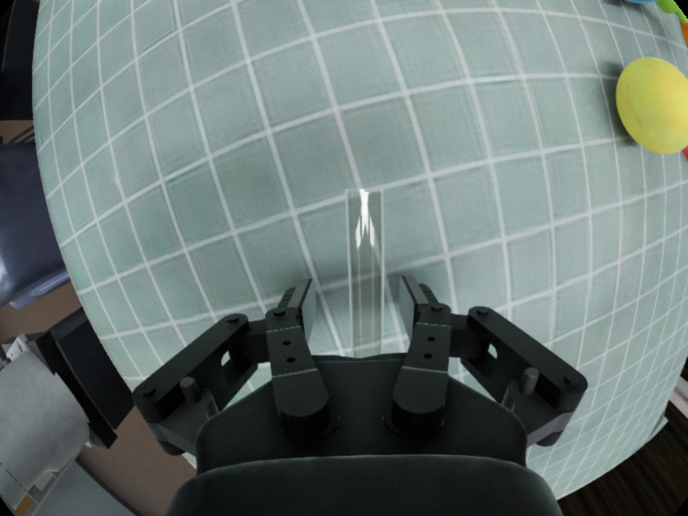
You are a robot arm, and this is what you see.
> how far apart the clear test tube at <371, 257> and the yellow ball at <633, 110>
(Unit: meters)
0.191
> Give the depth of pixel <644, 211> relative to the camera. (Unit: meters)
0.140
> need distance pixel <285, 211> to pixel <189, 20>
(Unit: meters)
0.146
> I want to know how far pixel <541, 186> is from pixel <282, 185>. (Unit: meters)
0.154
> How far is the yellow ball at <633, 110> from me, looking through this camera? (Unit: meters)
0.094
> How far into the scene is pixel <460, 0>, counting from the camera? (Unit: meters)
0.112
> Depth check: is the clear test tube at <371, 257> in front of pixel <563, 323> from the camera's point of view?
yes
